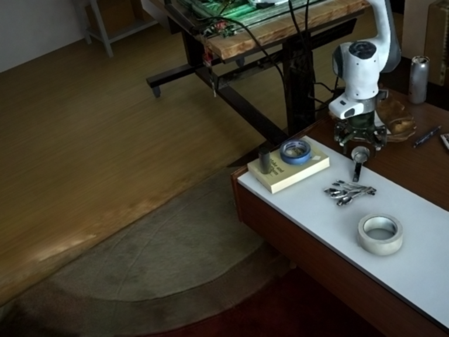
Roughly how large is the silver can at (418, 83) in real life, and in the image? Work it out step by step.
Actual size ≈ 15.9 cm
Edge pixels: (416, 104), (421, 56)
Size in the image = √((421 − 416)² + (104 − 56)²) = 48 px
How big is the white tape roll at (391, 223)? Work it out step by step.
Actual size ≈ 10.6 cm
Edge pixels: (357, 234), (402, 234)
Size in the image = 402 − 357 = 45 px
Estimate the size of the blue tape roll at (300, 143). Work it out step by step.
Actual size ≈ 9.2 cm
Edge pixels: (280, 152), (310, 152)
Size in the image = 310 − 280 = 30 px
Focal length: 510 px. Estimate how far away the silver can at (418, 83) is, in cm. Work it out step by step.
Depth = focal length × actual size ÷ size in the image = 510 × 15.9 ÷ 48 = 168.9 cm
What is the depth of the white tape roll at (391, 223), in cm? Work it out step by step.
Depth = focal length × actual size ÷ size in the image = 510 × 10.6 ÷ 45 = 120.1 cm
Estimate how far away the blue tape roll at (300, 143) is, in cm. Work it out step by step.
Depth = focal length × actual size ÷ size in the image = 510 × 9.2 ÷ 30 = 156.4 cm
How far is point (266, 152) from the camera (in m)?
1.459
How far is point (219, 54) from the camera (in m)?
1.608
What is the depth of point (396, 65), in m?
1.383
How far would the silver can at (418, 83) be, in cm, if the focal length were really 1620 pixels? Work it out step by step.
Depth = focal length × actual size ÷ size in the image = 1620 × 15.9 ÷ 48 = 536.6 cm
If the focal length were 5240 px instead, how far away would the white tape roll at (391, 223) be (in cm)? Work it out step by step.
Depth = focal length × actual size ÷ size in the image = 5240 × 10.6 ÷ 45 = 1234.3 cm
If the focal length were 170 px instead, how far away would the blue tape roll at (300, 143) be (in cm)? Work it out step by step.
Depth = focal length × actual size ÷ size in the image = 170 × 9.2 ÷ 30 = 52.1 cm
